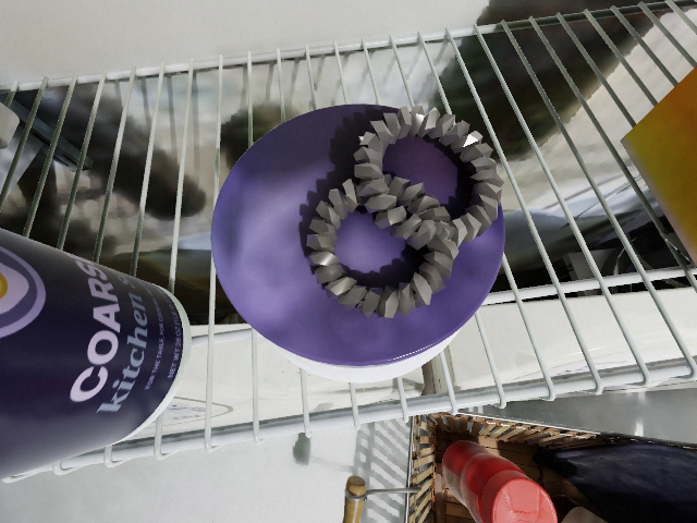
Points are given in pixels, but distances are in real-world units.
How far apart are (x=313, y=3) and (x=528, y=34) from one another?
22.9cm

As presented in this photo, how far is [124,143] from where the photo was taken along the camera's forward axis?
0.343 meters

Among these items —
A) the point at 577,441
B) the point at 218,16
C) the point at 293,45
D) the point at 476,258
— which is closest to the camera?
the point at 476,258

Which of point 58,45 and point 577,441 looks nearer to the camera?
point 58,45

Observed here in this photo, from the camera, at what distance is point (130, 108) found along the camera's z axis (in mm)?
303

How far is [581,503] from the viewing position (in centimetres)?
35.3

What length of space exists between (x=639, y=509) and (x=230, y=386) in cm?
48.9

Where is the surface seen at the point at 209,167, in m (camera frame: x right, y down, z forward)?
(-0.202, -0.137, 0.401)

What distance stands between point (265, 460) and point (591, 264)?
1.493 ft

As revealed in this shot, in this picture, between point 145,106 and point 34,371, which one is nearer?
point 34,371

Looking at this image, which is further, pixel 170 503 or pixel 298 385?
pixel 170 503

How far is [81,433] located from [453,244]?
14.6 cm

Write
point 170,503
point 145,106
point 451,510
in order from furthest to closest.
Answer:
point 170,503 > point 451,510 > point 145,106

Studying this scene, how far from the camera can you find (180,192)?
0.629 feet

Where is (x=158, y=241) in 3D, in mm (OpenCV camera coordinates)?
(-393, -42, 571)

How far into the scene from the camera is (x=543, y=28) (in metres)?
0.291

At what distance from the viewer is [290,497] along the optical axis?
1.257ft

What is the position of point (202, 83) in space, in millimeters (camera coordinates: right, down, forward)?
(-154, -187, 290)

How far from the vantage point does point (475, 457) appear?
1.025ft

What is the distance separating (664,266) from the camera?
83.1 centimetres

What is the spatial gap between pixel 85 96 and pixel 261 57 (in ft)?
0.650

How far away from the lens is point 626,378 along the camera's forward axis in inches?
5.65

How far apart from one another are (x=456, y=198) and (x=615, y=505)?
486 mm
